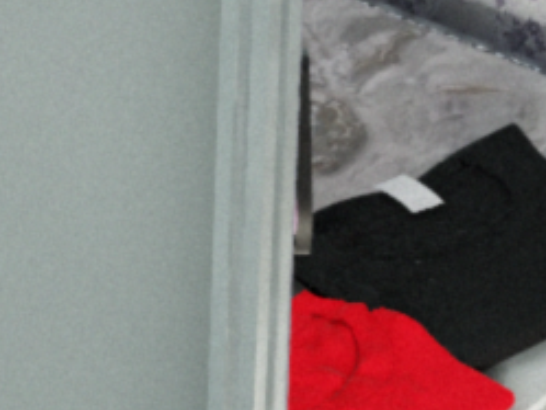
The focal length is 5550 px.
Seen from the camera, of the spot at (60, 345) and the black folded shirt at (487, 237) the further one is the black folded shirt at (487, 237).
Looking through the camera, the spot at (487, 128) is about 14 ft away.
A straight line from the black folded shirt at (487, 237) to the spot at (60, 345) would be 4 ft long.
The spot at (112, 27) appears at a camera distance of 9 ft.
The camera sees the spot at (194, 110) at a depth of 9 ft.
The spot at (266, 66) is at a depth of 9 ft.
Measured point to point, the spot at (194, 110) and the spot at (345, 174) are 4 ft apart.
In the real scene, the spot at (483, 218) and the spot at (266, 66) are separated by 4 ft, point to point.
